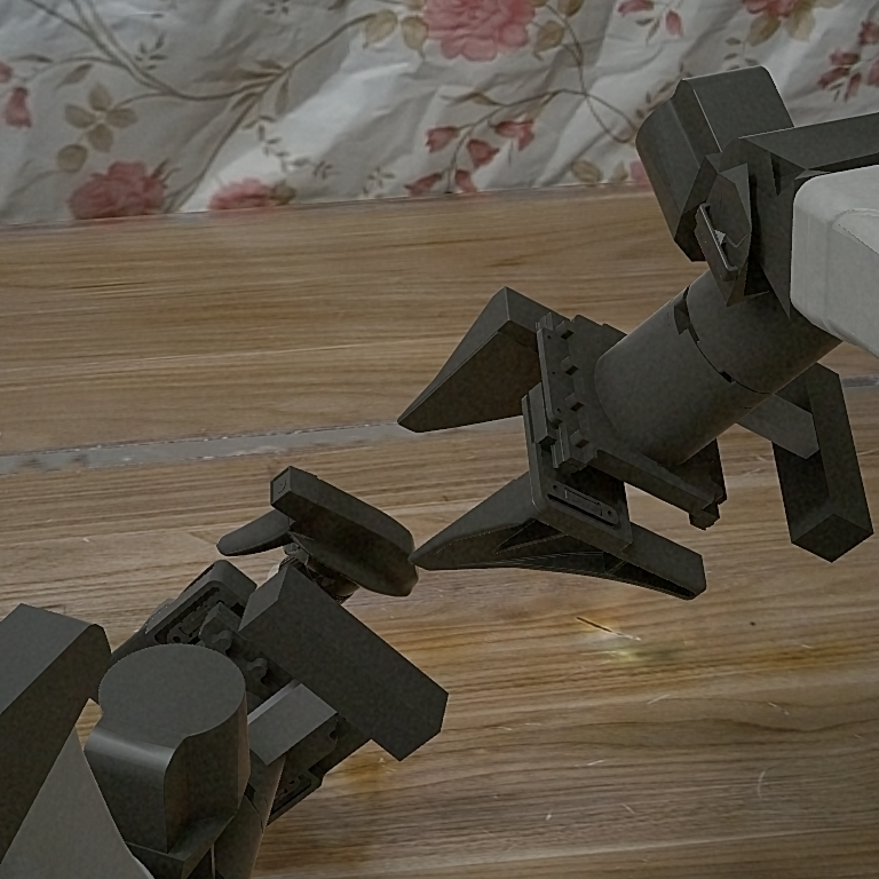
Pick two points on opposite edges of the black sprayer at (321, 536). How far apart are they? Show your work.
Real size ~ 7.5 cm
Edges: (266, 513), (418, 578)
Apparent size = sqrt((418 - 266)**2 + (578 - 513)**2) = 165 px
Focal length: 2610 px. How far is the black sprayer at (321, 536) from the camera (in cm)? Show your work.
Depth = focal length * real size / apparent size = 2610 * 7.5 / 165 = 118.6 cm
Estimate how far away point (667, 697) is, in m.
1.372
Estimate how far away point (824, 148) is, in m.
0.976
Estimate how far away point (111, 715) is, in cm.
100.1
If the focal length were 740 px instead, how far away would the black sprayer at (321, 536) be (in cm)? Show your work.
Depth = focal length * real size / apparent size = 740 * 7.5 / 165 = 33.6 cm
